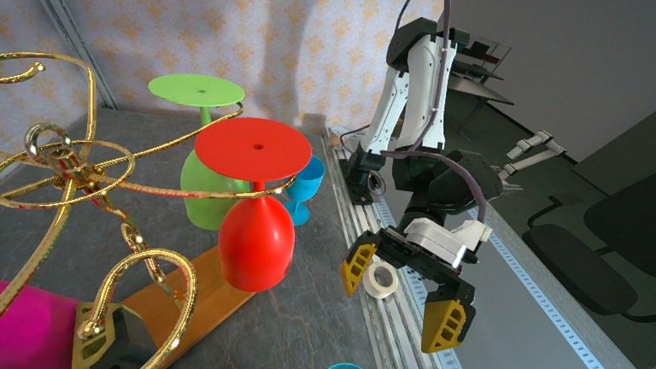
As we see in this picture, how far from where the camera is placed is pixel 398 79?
16.40 inches

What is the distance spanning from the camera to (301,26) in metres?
0.602

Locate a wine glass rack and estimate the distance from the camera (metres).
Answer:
(188, 297), 0.078 metres

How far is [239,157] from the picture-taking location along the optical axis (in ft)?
0.417

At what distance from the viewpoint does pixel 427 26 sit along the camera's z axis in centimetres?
31.6

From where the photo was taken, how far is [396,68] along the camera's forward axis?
1.323ft

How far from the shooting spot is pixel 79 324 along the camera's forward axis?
0.140 m

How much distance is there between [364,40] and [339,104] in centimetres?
22.4

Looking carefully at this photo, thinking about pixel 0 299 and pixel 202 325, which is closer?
pixel 0 299

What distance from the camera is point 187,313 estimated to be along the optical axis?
0.075 m

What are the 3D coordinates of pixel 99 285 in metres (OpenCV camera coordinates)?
(-0.375, 0.166, 0.329)

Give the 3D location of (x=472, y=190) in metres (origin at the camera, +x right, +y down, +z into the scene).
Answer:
(0.149, 0.006, 0.205)

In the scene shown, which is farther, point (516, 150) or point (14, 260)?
point (516, 150)

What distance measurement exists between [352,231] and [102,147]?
2.244 feet

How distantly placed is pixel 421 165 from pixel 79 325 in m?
0.396

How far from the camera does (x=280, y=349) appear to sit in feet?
1.083

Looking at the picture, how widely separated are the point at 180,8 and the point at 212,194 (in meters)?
0.705

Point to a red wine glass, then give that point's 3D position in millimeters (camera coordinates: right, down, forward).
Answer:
(247,138), at (-58, -33, 145)

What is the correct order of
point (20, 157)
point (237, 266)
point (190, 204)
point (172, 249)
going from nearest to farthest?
1. point (20, 157)
2. point (237, 266)
3. point (190, 204)
4. point (172, 249)

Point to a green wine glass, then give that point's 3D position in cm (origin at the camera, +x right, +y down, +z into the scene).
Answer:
(214, 90), at (-11.1, -9.2, 19.6)
